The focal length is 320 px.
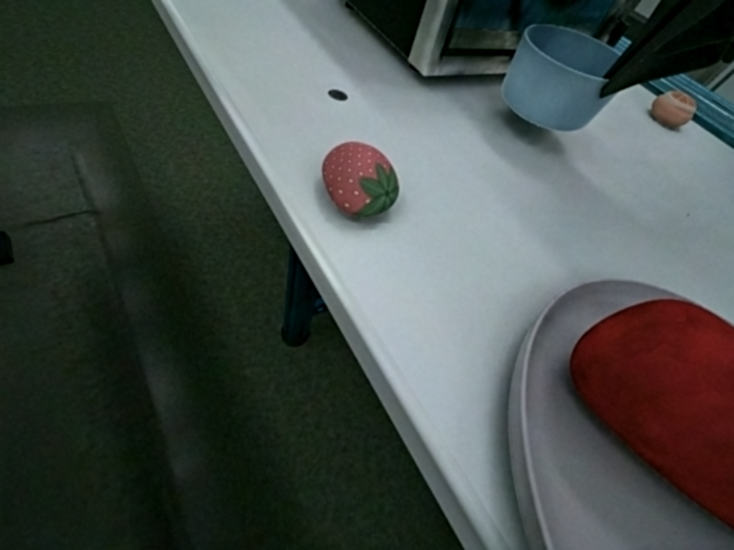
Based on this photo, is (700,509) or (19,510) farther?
(19,510)

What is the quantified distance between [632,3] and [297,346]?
82.8 centimetres

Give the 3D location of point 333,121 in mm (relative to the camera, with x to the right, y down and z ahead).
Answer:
(-30, -136, 283)

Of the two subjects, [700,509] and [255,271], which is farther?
[255,271]

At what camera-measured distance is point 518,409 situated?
0.15 m

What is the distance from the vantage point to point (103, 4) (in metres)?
1.36

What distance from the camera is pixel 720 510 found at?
0.452 ft

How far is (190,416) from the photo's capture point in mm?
627

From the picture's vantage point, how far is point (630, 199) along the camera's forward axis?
34.2 centimetres

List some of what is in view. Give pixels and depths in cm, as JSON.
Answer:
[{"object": "blue container", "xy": [567, 73], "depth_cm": 27.8}, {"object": "light red strawberry", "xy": [344, 174], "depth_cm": 20.4}]

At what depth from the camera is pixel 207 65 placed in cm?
28.2

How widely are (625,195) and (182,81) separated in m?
1.45

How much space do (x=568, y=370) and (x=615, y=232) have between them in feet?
0.59

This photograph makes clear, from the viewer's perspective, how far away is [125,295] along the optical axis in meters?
0.72

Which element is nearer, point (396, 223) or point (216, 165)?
point (396, 223)

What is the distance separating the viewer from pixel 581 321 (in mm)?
219

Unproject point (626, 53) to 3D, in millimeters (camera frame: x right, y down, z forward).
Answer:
(214, -182, 262)

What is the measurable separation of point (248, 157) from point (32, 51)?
4.951ft
